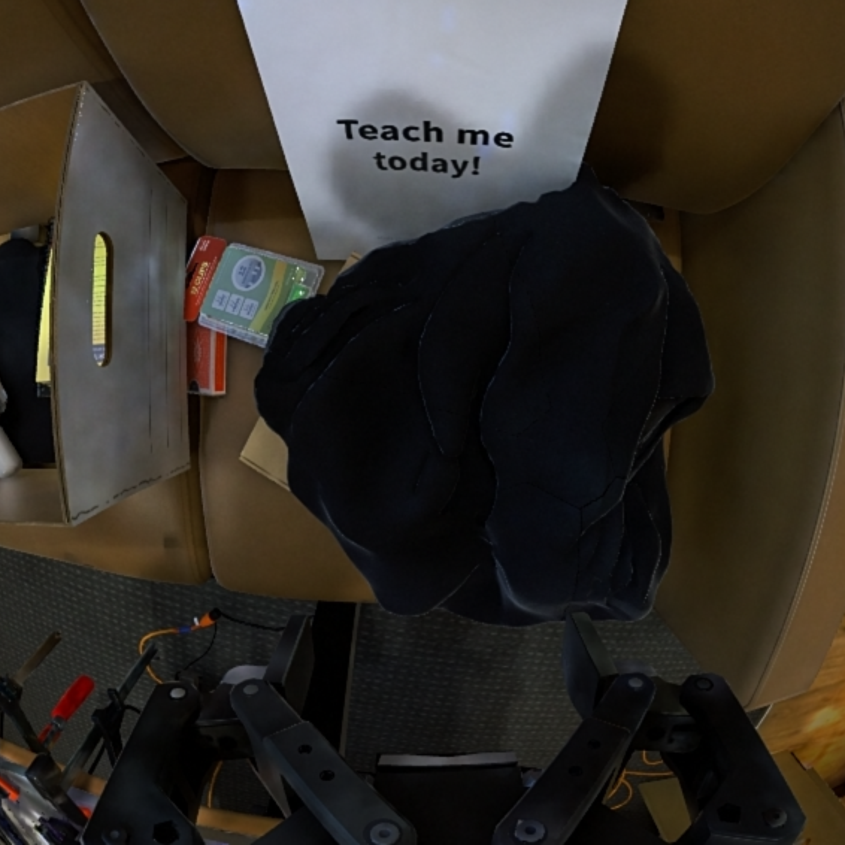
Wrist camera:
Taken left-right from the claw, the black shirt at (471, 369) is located 3 centimetres to the right.
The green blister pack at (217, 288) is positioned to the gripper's left.
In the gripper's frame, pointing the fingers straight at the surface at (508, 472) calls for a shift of 5 centimetres to the right and 1 centimetre up.
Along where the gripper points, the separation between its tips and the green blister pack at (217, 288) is 32 centimetres.
